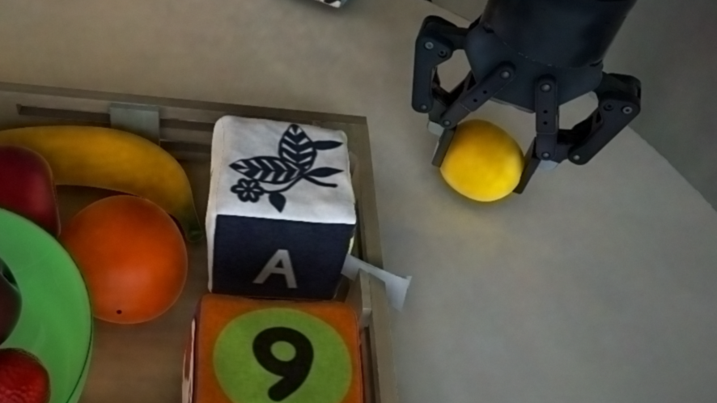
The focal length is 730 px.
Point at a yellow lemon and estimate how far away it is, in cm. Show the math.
Position in the image: (484, 167)
Edge pixels: (470, 198), (499, 126)
Span in the image = √((499 - 470)² + (198 - 126)²) = 78 px
True span ≈ 5.4 cm
Depth = focal length × true span / span in the image = 730 × 5.4 / 78 = 50.5 cm
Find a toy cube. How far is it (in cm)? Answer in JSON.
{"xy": [303, 231], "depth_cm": 39.3}
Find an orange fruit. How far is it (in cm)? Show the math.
Position in the image: (133, 282)
Edge pixels: (101, 199), (156, 317)
Span in the image = √((156 - 101)² + (317 - 199)²) = 130 px
True span ≈ 7.0 cm
Depth = focal length × true span / span in the image = 730 × 7.0 / 130 = 39.3 cm
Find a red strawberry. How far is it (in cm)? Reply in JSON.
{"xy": [9, 389], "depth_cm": 34.1}
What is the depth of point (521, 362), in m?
0.45
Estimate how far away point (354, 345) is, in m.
0.35
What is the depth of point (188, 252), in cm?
46.2
